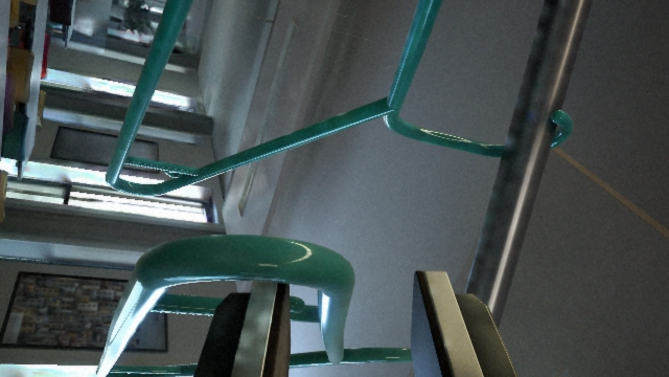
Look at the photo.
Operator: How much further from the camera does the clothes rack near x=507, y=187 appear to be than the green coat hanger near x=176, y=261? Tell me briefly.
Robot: by 22.4 cm
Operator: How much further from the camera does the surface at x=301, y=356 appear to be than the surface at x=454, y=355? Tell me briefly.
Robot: by 24.1 cm
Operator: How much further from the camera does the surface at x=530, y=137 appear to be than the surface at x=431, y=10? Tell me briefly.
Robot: by 10.1 cm
